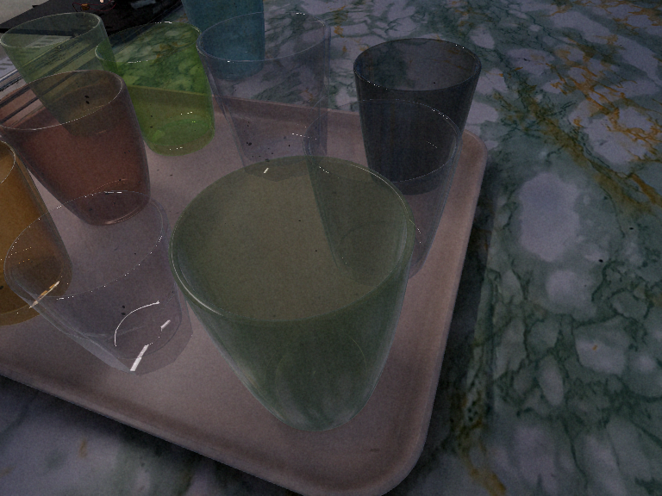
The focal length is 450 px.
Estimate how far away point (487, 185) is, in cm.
30.7
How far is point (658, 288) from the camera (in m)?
0.238
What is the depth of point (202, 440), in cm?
18.9
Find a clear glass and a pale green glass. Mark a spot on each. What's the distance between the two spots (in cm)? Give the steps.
Clear glass: pixel (52, 265), depth ≈ 19.9 cm
Pale green glass: pixel (296, 305), depth ≈ 21.6 cm
Difference across the image ≈ 10.9 cm
Depth difference = 21.6 − 19.9 = 1.7 cm
Distance = √(difference across the image² + depth difference²) = √(10.9² + 1.7²) = 11.0 cm
